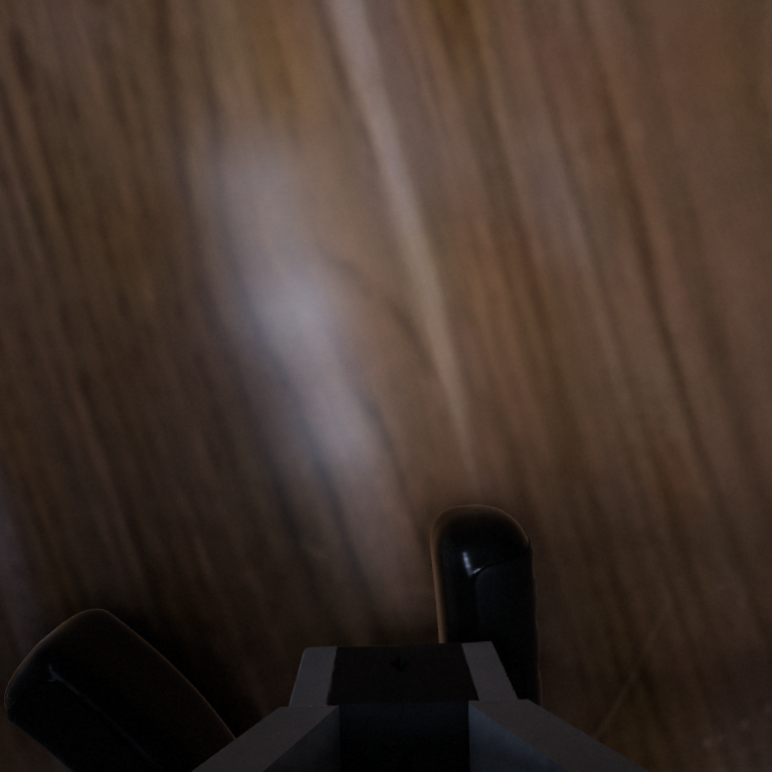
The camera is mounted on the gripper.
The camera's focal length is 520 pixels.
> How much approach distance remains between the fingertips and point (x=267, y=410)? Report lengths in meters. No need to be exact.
0.03 m
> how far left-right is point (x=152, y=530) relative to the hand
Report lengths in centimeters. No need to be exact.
Left by 5 cm
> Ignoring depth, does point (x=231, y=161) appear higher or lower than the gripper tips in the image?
Higher
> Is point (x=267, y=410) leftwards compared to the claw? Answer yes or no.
Yes
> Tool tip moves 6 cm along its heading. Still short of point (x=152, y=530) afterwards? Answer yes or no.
No
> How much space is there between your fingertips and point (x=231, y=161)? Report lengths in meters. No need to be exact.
0.11 m
